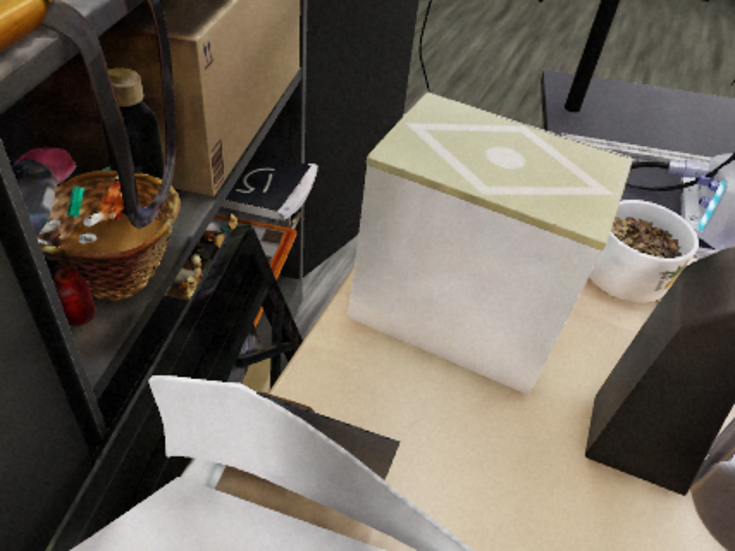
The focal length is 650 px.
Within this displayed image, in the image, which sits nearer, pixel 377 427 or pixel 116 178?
pixel 377 427

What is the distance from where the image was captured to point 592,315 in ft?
1.84

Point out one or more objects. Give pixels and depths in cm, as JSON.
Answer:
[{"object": "white box", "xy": [441, 245], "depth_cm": 44.1}, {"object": "black wedge-shaped block", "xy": [716, 297], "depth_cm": 35.6}]

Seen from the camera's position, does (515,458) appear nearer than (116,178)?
Yes

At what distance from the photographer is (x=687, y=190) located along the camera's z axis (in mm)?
1046

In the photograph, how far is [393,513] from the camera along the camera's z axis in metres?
0.34

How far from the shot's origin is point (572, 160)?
1.470ft

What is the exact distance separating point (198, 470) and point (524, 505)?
0.21 m

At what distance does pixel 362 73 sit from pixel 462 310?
124.1cm

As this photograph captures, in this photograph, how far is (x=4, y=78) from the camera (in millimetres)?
504

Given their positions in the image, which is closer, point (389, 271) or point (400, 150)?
point (400, 150)

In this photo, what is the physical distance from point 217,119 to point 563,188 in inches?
26.68

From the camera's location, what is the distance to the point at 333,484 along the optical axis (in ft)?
1.17

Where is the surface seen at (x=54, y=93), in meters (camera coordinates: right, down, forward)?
(-0.469, -0.272, 0.955)

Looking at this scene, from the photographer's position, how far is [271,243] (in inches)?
53.02

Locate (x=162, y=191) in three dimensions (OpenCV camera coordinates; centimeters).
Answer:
(-24.8, -10.1, 77.4)

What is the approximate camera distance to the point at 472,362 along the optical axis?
0.50 metres

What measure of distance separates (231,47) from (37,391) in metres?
0.57
